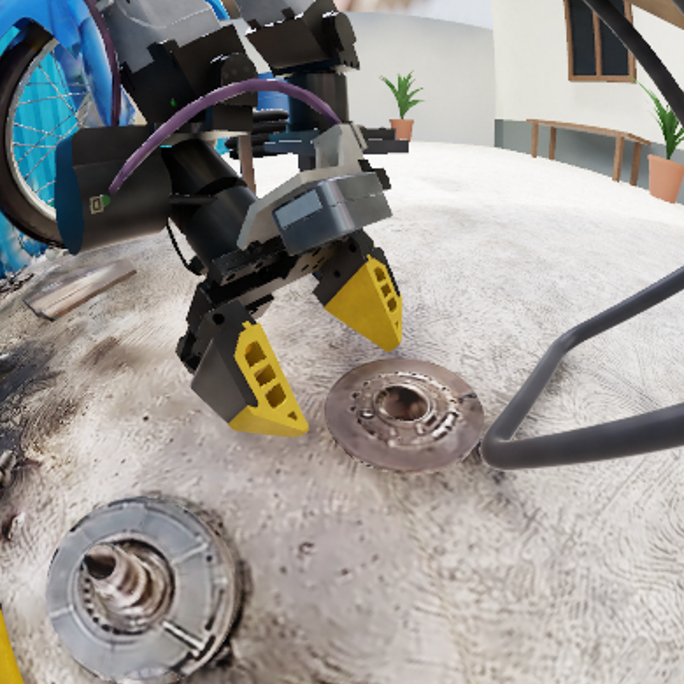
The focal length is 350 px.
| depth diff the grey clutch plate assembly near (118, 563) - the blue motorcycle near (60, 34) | -14 centimeters |
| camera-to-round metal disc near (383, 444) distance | 18 centimeters |
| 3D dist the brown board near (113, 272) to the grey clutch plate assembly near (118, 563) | 47 centimeters |
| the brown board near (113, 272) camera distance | 45 centimeters |
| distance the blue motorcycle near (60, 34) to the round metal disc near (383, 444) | 65 centimeters |
